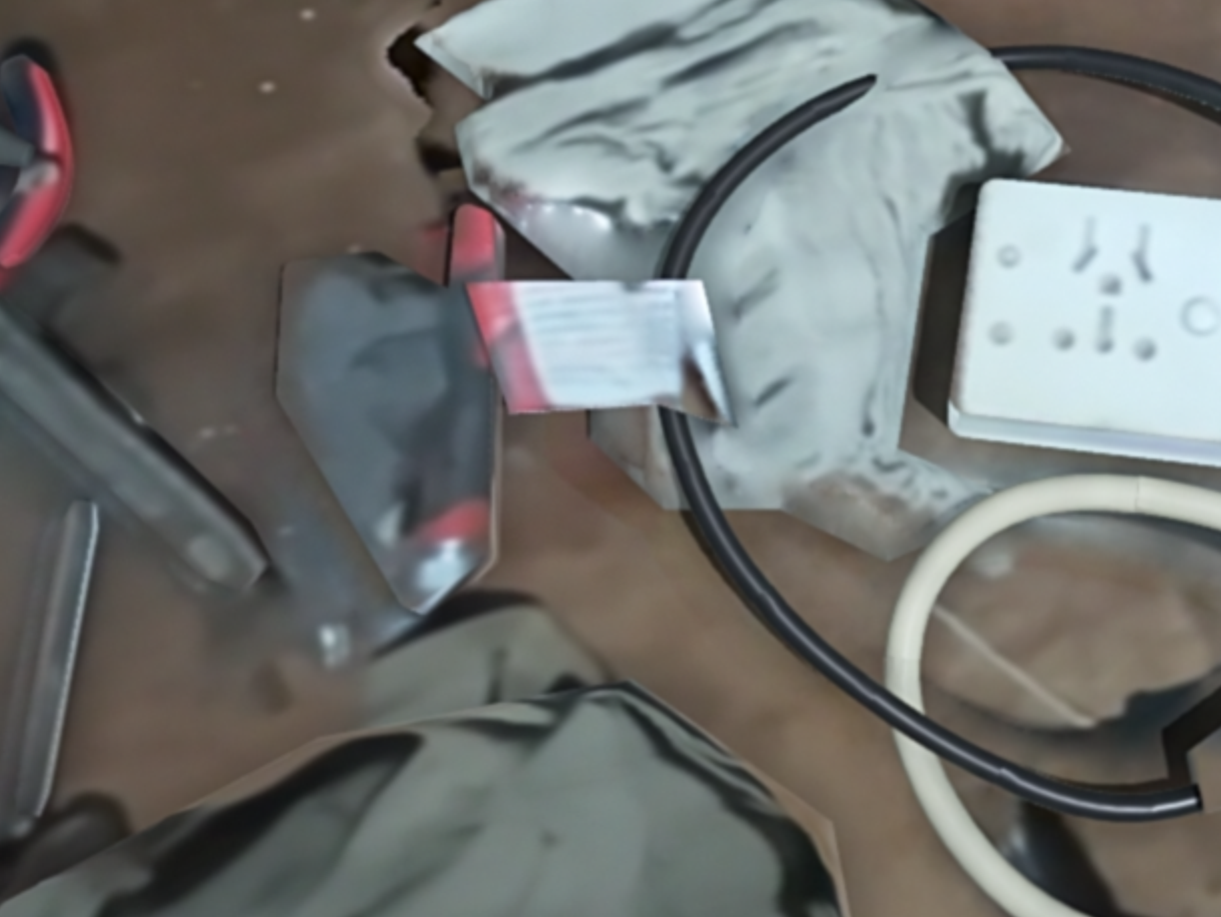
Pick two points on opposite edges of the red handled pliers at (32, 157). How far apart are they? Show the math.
True size ≈ 5.2 cm
Endpoints: (22, 261), (42, 68)
Size in pixels = √((42 − 22)² + (261 − 68)²) = 194 px
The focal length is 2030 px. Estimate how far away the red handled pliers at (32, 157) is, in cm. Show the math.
Distance = focal length × true size / size in pixels = 2030 × 5.2 / 194 = 54.4 cm
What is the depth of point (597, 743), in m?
0.467
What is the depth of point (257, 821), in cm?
46.3
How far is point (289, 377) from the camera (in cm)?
50.4
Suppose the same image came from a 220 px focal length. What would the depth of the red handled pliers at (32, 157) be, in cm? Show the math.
Distance = focal length × true size / size in pixels = 220 × 5.2 / 194 = 5.9 cm
